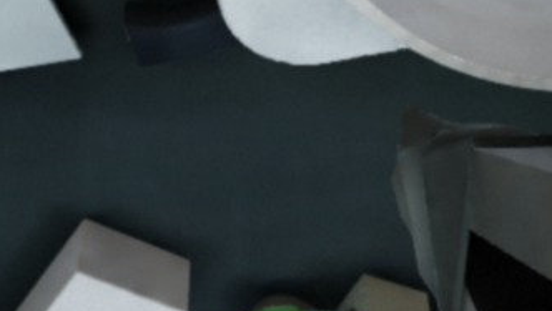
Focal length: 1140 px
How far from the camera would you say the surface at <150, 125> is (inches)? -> 12.2
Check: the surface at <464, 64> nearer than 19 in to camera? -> Yes
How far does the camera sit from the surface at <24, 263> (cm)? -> 34.9
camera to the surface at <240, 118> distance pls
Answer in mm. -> 310
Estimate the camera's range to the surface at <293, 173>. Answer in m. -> 0.324
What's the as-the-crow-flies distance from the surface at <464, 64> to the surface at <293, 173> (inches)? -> 4.7
